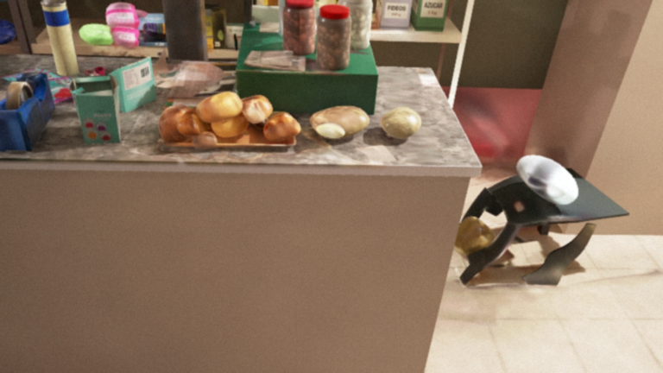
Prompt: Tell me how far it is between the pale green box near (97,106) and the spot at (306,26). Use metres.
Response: 0.55

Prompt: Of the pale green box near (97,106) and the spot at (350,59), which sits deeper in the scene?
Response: spot at (350,59)

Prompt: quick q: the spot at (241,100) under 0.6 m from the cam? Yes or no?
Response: no

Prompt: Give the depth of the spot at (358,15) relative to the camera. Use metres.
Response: 1.51

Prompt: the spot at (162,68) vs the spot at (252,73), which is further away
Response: spot at (162,68)

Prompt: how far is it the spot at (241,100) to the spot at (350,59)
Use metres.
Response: 0.33

